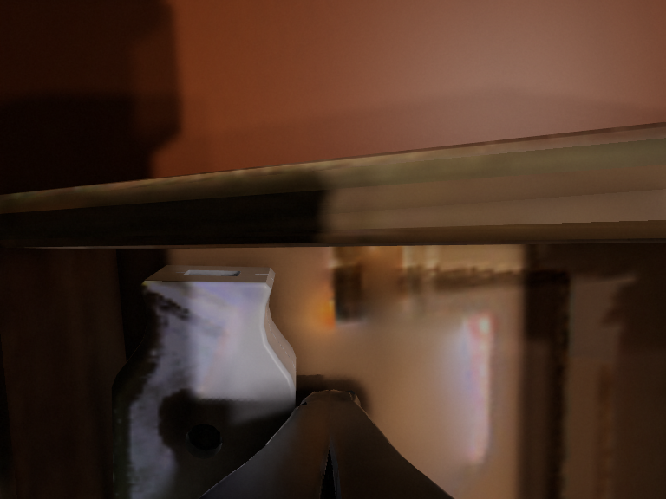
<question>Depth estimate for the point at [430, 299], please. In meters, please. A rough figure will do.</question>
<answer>The point at [430, 299] sits about 0.10 meters away.</answer>
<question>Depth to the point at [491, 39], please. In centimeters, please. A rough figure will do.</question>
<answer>Roughly 11 centimeters.</answer>
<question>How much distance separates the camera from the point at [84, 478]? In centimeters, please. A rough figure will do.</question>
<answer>8 centimeters, roughly.</answer>
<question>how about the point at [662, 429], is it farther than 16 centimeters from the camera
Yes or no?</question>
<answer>no</answer>
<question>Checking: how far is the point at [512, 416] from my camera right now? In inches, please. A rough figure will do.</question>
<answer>4 inches from the camera.</answer>
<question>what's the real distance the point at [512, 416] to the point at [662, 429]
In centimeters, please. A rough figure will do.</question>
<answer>Estimated: 3 centimeters.</answer>
